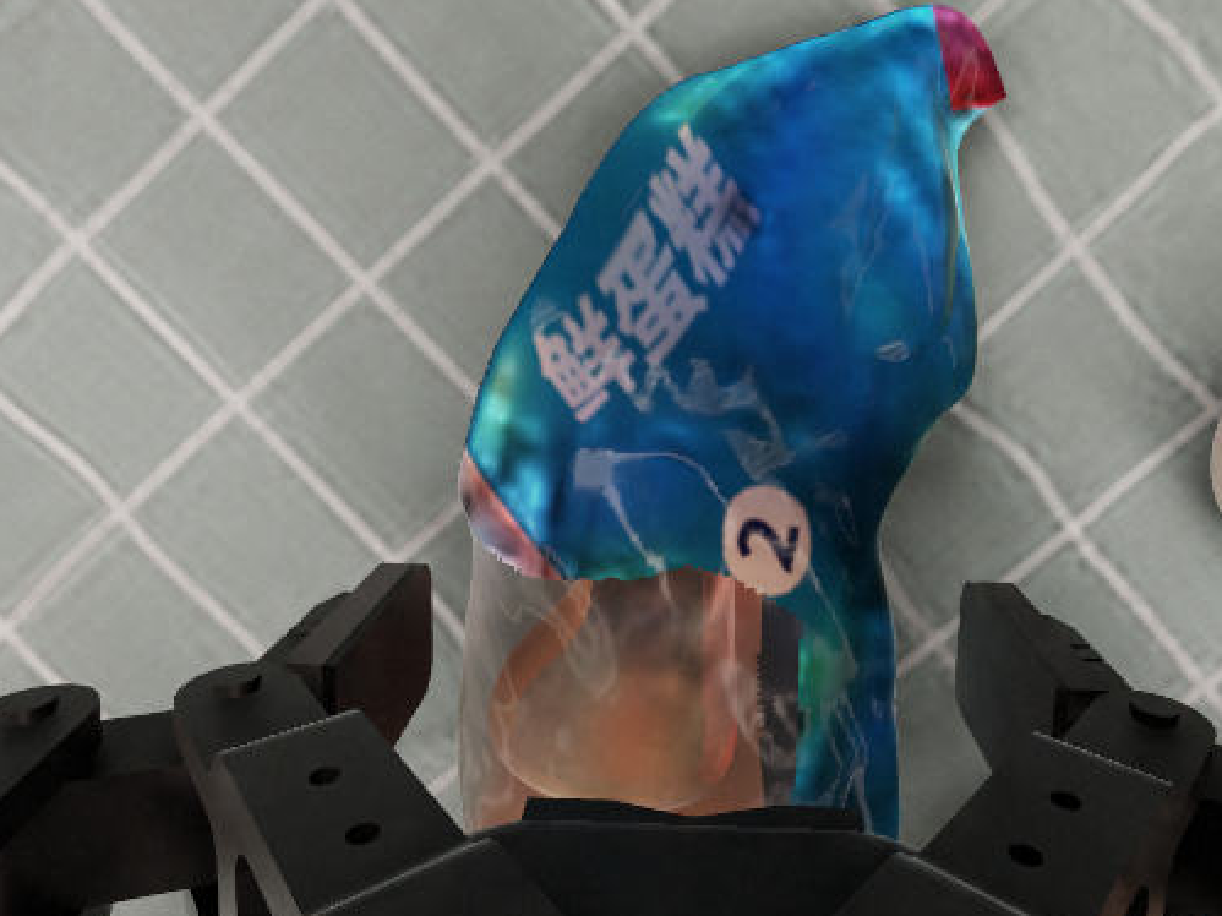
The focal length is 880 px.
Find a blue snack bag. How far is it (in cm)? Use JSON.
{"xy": [740, 373], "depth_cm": 14.2}
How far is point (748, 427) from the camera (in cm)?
14.2
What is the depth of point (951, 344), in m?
0.15
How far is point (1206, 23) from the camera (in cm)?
17.6
